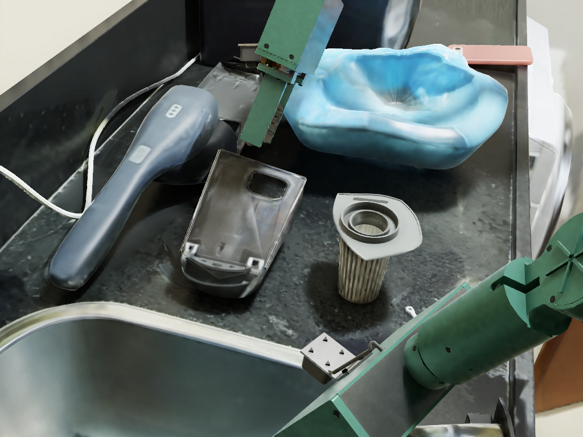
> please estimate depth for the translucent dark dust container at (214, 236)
69.6cm.
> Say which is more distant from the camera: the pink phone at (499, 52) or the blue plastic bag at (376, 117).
The pink phone.
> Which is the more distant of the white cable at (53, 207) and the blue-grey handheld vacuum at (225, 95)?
The blue-grey handheld vacuum.
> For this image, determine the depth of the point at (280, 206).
72.2cm.
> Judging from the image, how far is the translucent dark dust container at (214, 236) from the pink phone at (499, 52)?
77.9cm.
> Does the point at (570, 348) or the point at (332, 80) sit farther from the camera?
The point at (570, 348).
